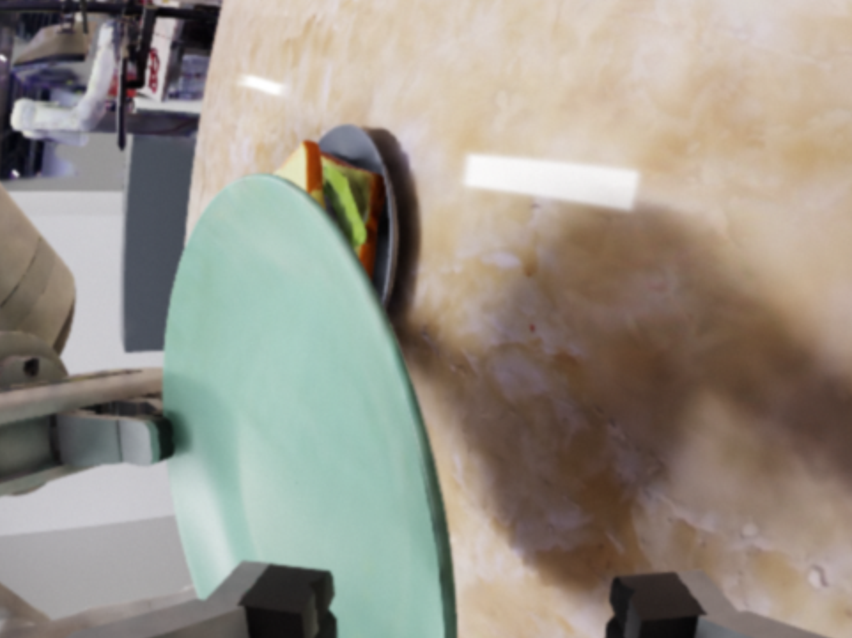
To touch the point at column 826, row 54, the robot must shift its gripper 0.119 meters to the right, 0.138 meters up and 0.073 meters forward.
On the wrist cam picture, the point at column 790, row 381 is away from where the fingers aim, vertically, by 0.026 meters up.
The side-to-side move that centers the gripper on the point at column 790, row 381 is 0.107 meters to the right.
